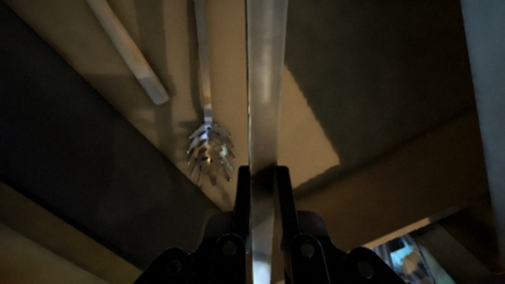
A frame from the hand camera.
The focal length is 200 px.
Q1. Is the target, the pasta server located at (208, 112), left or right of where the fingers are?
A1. left

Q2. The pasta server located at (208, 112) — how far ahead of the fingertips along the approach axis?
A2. about 4.9 inches

